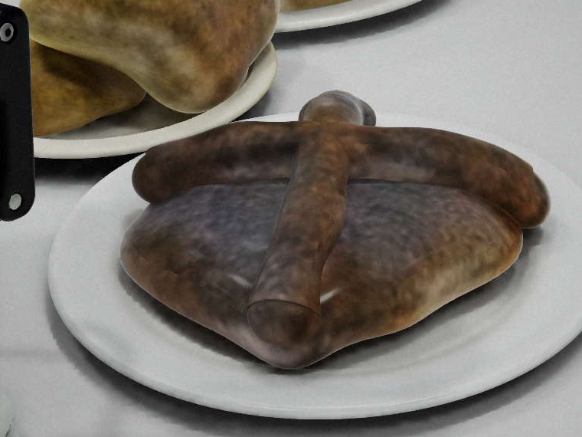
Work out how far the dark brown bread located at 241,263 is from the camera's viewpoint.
47.3 centimeters
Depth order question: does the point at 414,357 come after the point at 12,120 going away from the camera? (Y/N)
Y
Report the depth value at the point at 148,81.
58.7 centimeters
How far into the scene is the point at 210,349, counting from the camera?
47.9 centimeters
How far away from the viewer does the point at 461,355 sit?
46.3 centimeters
